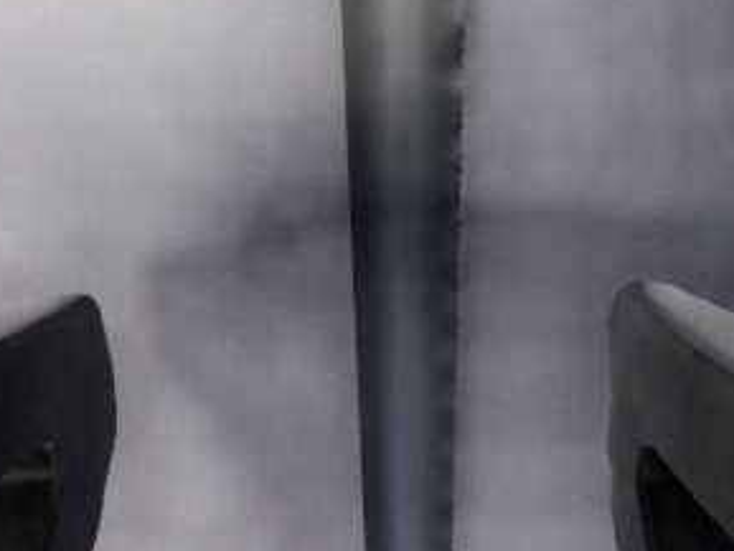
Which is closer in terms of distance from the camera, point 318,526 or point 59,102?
point 59,102

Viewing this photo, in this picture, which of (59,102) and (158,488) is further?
(158,488)

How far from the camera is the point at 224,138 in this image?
88 mm

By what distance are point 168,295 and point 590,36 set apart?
48 mm

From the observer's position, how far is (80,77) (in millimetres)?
86

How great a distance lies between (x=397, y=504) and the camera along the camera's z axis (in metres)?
0.109

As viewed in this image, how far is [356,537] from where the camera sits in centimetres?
11.3

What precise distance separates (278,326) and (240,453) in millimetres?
18

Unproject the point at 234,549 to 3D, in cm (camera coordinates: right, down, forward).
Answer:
(-1.6, 3.3, 11.6)

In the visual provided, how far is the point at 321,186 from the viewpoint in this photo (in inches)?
3.55

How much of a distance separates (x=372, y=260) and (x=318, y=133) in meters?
0.013

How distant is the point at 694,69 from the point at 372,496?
0.057 m

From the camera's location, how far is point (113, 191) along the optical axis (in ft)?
0.301

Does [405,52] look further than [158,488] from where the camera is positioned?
No

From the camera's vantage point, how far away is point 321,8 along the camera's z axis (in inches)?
3.22

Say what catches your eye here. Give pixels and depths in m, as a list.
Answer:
- grey saw blade (407, 245): 0.091 m

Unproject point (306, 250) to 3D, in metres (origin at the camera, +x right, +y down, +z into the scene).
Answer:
(-0.006, -0.002, 0.094)

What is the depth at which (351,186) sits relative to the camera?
8.9cm
